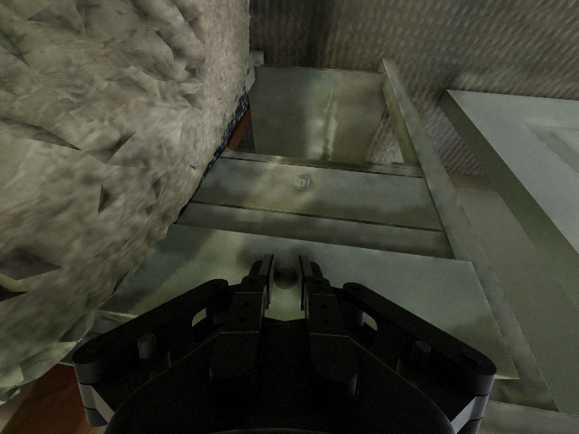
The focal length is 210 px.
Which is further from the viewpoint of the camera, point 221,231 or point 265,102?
point 265,102

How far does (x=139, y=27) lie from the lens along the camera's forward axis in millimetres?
93

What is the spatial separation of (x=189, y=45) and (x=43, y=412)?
0.38 metres

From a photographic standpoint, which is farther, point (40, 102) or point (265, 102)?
point (265, 102)

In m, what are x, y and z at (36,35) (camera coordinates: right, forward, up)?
(-0.083, 0.071, 0.059)

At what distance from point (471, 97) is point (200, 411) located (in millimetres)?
762

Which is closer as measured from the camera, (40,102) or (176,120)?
(40,102)

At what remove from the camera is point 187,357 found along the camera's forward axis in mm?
62

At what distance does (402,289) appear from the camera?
158 millimetres

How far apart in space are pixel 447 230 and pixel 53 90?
0.28 m

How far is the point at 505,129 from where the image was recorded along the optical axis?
1.471 ft

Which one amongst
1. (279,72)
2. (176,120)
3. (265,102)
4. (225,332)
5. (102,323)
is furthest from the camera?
(265,102)

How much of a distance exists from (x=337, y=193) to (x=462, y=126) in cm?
44.7

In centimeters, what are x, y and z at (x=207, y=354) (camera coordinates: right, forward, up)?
(-2.6, 6.4, -4.4)

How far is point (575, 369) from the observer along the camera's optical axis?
0.41 meters

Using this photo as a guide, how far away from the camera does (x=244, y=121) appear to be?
2.079ft

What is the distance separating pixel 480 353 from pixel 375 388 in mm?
40

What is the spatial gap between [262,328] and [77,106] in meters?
0.11

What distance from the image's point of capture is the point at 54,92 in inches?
2.91

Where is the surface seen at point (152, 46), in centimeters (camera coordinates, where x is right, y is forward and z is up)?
(-6.2, 9.9, 7.7)

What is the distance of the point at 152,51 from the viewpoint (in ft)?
0.33

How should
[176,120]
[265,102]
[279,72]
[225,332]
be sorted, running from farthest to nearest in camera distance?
[265,102] > [279,72] > [176,120] > [225,332]

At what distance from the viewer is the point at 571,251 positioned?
10.41 inches
